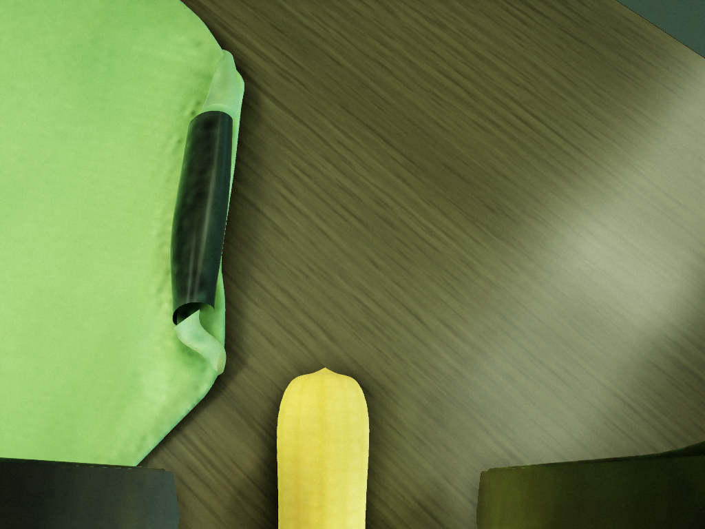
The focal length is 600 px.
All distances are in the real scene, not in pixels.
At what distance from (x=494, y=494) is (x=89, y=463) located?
60mm

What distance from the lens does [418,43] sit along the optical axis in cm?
15.8

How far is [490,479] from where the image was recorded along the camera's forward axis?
99 mm

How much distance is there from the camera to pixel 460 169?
146 millimetres

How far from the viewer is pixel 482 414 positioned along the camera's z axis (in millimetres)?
129

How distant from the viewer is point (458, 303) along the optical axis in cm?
13.6

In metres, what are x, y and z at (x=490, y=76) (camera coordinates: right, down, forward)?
(0.035, -0.048, 0.154)

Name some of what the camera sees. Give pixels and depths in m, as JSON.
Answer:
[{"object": "yellow corn", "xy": [306, 445], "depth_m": 0.110}]

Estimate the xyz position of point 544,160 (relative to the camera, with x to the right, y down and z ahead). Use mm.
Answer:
(47, -25, 147)

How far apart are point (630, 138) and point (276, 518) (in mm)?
121

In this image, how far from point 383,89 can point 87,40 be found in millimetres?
78

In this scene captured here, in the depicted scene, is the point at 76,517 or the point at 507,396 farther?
the point at 507,396

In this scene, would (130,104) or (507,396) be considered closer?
(507,396)

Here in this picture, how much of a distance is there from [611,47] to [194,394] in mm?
134

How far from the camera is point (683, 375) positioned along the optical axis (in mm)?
131

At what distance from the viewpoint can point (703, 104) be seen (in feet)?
0.495

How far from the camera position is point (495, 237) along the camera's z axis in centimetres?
14.1

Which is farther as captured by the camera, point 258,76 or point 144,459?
point 258,76
